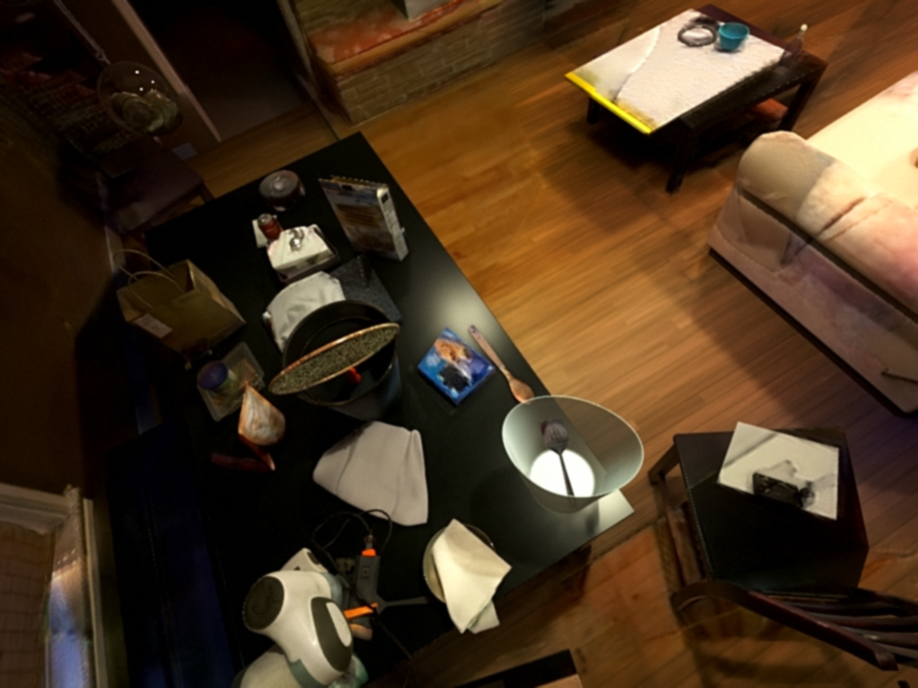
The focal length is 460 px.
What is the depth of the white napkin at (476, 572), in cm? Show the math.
Physical span ~ 15.5 cm
Endpoints: (441, 582), (508, 564)
Apparent span = sqrt((508 - 441)**2 + (582 - 564)**2) = 69 px
Distance from the camera = focal length * physical span / apparent span = 460 * 15.5 / 69 = 103.3 cm
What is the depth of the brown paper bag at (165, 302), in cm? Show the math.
Physical span ~ 22.8 cm
Endpoints: (139, 329), (199, 269)
Apparent span = sqrt((199 - 139)**2 + (329 - 269)**2) = 85 px
Distance from the camera = focal length * physical span / apparent span = 460 * 22.8 / 85 = 123.4 cm
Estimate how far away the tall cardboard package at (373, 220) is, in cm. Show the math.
Physical span ~ 29.7 cm
Endpoints: (352, 179), (393, 259)
Apparent span = sqrt((393 - 352)**2 + (259 - 179)**2) = 90 px
Distance from the camera = focal length * physical span / apparent span = 460 * 29.7 / 90 = 151.8 cm
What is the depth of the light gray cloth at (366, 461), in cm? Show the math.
Physical span ~ 28.5 cm
Endpoints: (330, 448), (426, 484)
Apparent span = sqrt((426 - 330)**2 + (484 - 448)**2) = 103 px
Distance from the camera = focal length * physical span / apparent span = 460 * 28.5 / 103 = 127.3 cm
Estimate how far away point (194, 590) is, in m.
1.431
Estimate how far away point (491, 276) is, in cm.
240.7
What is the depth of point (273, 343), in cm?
146.1
